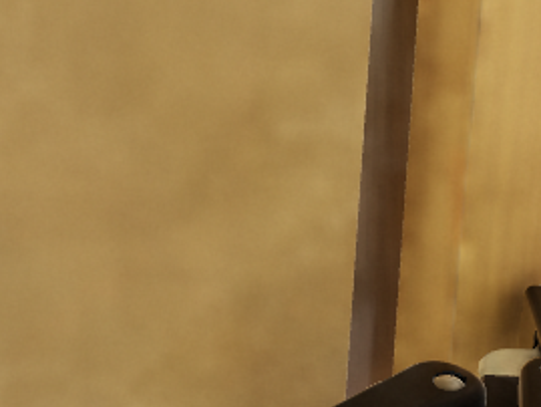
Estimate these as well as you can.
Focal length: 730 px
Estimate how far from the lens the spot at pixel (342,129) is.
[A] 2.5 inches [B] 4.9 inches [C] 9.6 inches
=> B
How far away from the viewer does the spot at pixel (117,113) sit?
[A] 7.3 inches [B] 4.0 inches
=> B
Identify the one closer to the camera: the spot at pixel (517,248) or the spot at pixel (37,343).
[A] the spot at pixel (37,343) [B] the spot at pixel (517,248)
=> A
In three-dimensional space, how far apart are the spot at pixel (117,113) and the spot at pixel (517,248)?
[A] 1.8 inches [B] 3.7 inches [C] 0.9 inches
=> B
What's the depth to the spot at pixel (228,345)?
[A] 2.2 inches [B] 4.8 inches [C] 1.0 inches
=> B
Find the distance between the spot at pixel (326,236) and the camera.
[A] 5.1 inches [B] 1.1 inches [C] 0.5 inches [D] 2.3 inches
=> A
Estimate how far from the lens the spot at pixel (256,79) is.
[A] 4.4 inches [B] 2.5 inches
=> A
